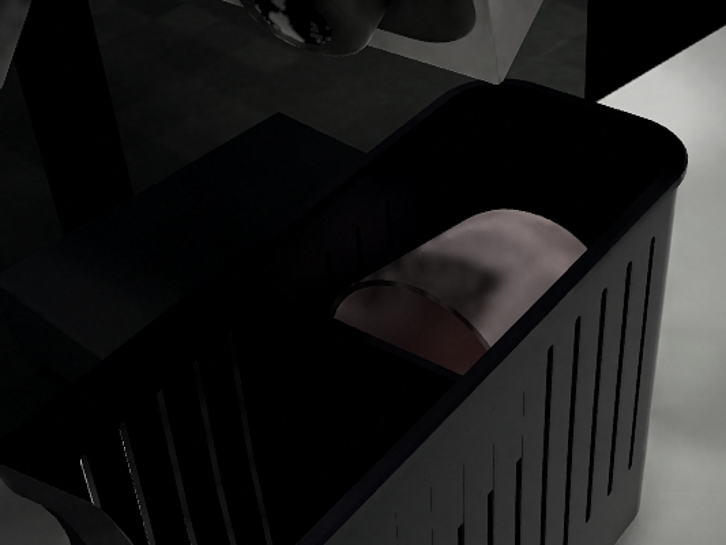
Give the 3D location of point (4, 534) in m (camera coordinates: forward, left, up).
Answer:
(0.094, 0.026, -0.019)

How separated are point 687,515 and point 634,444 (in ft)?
0.13

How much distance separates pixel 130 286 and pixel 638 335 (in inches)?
45.47

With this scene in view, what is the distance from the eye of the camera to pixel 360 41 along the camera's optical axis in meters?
0.17

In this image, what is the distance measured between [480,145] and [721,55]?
0.25 metres

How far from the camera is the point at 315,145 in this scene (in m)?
1.60

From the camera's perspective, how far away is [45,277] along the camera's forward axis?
1431 millimetres

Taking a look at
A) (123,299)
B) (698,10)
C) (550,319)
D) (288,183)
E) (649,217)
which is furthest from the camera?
(288,183)

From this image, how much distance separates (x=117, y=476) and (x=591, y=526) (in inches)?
4.87

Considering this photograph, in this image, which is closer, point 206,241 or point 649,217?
point 649,217

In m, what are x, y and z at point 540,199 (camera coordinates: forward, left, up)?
(0.322, -0.044, 0.018)

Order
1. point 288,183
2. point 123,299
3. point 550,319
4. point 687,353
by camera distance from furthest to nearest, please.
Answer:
1. point 288,183
2. point 123,299
3. point 687,353
4. point 550,319

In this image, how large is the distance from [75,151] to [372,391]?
4.527ft

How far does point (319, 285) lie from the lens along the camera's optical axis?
286mm

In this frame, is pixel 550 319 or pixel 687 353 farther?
pixel 687 353

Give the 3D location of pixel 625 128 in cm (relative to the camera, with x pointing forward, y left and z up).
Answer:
(29.4, -6.0, 3.3)

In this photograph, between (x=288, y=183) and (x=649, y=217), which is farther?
(x=288, y=183)

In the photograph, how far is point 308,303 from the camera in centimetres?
28.5

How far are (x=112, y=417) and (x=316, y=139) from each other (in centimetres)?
137.3

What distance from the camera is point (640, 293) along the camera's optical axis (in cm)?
28.6

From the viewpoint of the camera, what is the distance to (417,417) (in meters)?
0.25

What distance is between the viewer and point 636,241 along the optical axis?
273 mm

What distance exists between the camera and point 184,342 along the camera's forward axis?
0.26 m
